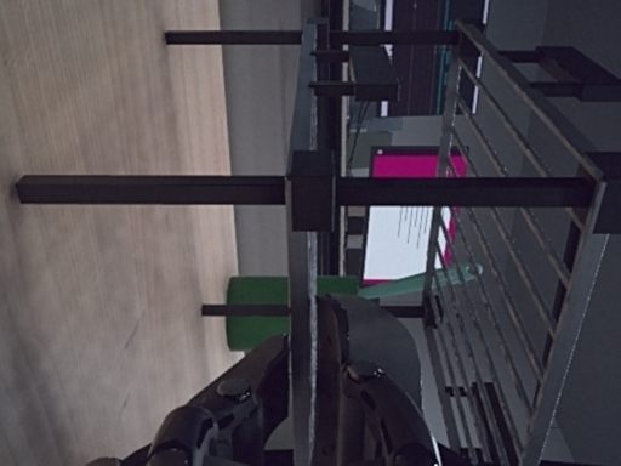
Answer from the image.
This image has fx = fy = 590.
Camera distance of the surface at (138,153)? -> About 258 millimeters.
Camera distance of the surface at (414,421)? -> About 115 millimeters.
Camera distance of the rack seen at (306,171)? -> About 144 millimeters.
